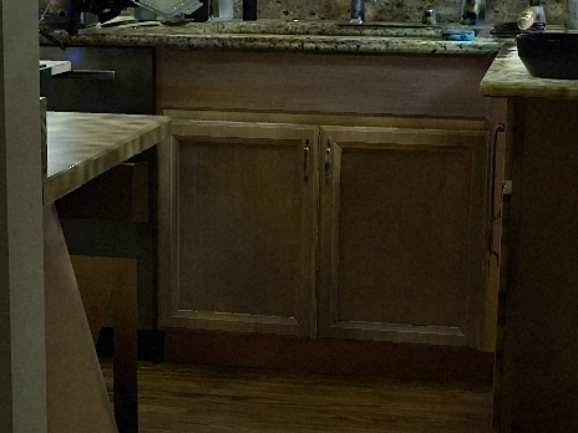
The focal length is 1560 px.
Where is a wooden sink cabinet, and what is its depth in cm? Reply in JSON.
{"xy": [388, 284], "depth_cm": 406.1}
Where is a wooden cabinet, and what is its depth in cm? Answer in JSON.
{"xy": [508, 168], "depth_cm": 306.3}
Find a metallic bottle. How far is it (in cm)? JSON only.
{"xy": [475, 18], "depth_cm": 436.4}
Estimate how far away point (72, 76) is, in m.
4.078
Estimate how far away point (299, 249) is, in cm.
408.4
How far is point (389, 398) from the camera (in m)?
4.016
